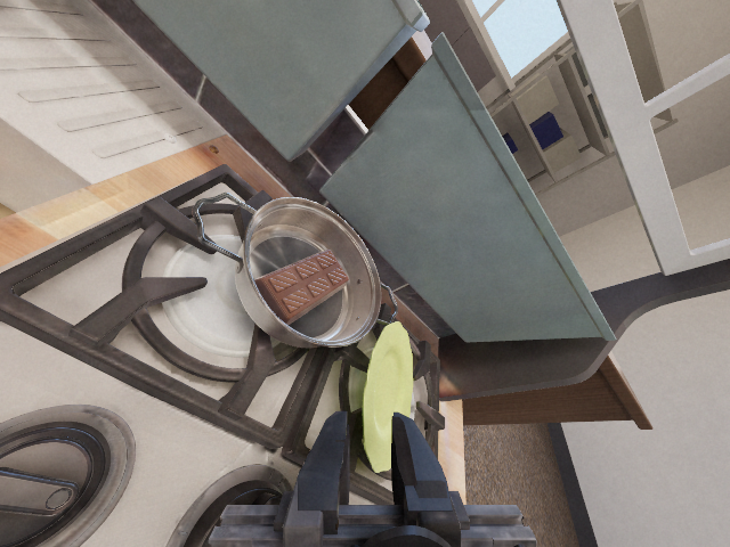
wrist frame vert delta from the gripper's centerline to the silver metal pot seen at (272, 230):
10.3 cm up.
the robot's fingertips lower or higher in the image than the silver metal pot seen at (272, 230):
Lower.
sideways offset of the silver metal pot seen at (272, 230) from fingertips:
6.6 cm to the left.
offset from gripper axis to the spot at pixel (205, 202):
7.9 cm to the left, then 11.3 cm up.
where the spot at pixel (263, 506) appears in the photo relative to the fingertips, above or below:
Below.
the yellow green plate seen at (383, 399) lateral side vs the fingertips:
Right.
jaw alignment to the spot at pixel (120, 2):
17.6 cm to the left, then 26.4 cm up.
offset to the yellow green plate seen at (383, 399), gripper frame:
1.1 cm to the right, then 1.5 cm down, then 5.0 cm forward.
